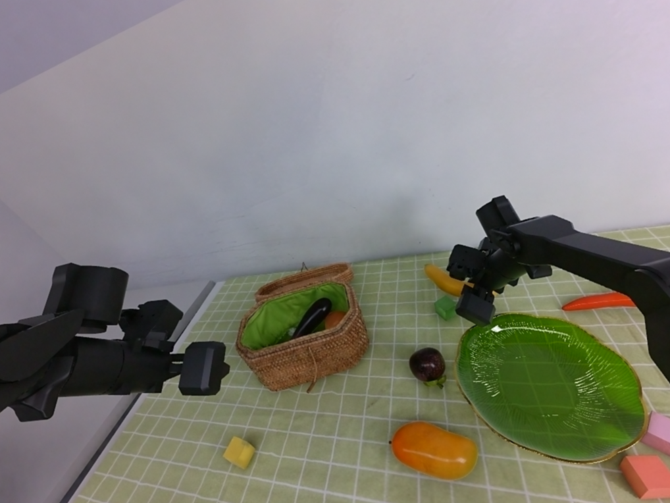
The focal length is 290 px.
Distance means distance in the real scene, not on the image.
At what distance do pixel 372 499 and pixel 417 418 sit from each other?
0.137 m

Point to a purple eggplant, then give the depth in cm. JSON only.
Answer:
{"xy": [309, 319], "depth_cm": 65.9}

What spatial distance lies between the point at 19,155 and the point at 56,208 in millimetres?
182

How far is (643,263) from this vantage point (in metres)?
0.251

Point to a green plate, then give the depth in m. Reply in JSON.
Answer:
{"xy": [577, 384], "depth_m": 0.467}

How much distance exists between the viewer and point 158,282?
1.152 meters

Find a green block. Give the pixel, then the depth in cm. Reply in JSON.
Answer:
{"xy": [445, 302], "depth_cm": 63.6}

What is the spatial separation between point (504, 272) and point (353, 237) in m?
0.444

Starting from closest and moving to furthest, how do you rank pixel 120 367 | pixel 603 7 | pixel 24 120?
1. pixel 120 367
2. pixel 603 7
3. pixel 24 120

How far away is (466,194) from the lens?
0.722 meters

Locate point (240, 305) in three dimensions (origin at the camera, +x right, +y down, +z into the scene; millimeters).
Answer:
(-291, 168, 897)

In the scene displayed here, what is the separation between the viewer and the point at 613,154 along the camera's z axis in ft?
2.017

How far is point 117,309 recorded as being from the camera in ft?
1.066

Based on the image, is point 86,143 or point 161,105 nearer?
point 161,105

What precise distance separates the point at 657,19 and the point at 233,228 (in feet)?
3.307

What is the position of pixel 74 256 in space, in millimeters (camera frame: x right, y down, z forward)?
(-1023, 20, 1140)

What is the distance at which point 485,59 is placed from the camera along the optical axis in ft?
1.813

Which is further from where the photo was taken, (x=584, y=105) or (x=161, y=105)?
(x=161, y=105)

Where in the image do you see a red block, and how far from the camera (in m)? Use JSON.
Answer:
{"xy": [645, 473], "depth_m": 0.348}

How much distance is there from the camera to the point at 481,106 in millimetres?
601

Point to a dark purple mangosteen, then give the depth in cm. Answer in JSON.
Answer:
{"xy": [430, 361], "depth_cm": 51.1}

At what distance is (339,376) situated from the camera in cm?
60.9

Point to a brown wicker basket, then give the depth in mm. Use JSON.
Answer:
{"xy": [270, 367], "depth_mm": 576}
